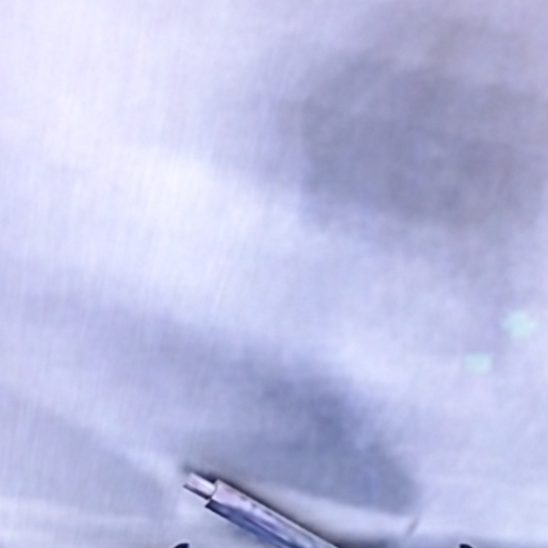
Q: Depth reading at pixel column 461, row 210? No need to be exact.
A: approx. 7 cm
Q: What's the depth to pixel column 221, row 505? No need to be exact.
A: approx. 9 cm
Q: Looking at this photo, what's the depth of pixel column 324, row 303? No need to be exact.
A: approx. 8 cm
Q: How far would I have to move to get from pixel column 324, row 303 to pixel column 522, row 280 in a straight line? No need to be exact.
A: approx. 3 cm
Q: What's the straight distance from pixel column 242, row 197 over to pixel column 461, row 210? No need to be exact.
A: approx. 3 cm
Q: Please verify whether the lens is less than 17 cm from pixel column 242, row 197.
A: yes
